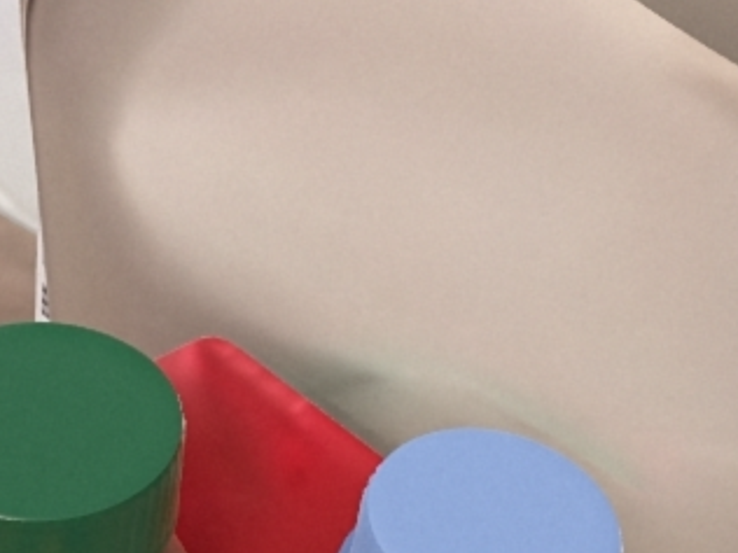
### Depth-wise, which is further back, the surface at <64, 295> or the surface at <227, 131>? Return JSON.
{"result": "surface at <64, 295>"}

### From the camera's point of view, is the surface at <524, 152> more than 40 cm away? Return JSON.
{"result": false}

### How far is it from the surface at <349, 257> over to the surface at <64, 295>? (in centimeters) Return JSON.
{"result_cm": 8.3}

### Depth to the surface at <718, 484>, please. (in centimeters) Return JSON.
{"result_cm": 27.5}

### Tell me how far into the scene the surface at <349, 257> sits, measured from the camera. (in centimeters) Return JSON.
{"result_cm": 28.7}

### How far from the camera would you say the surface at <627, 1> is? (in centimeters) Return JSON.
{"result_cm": 27.0}

